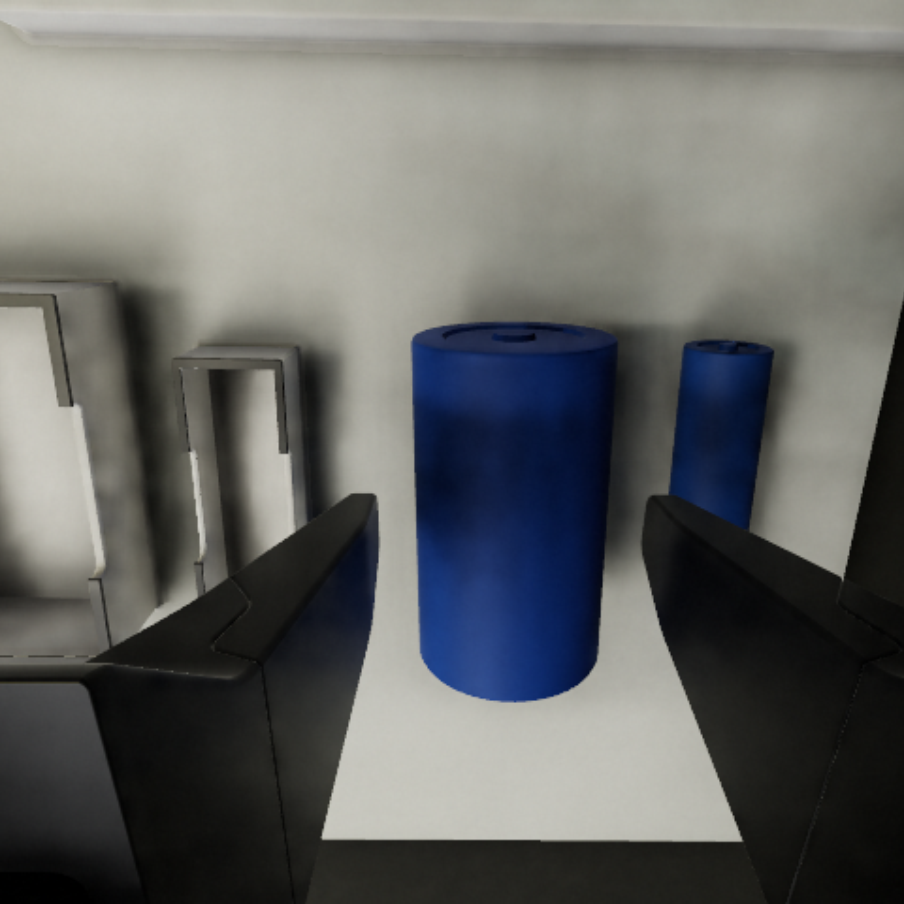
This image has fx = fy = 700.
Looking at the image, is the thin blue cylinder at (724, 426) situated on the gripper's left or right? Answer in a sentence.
Compared with the jaws, the thin blue cylinder at (724, 426) is off to the right.
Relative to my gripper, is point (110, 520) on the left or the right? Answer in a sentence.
Horizontally, point (110, 520) is offset from the gripper to the left.
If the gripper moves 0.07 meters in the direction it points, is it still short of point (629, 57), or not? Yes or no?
No
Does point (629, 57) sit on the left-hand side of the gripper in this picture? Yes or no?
No
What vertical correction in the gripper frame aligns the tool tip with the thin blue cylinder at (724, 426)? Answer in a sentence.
For the arm to point straight at the thin blue cylinder at (724, 426), its up/down shift in gripper coordinates is 1.3 centimeters up.
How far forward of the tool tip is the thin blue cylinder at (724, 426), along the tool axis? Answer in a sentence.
The gripper's remaining advance to be level with the thin blue cylinder at (724, 426) is 1.1 centimeters.
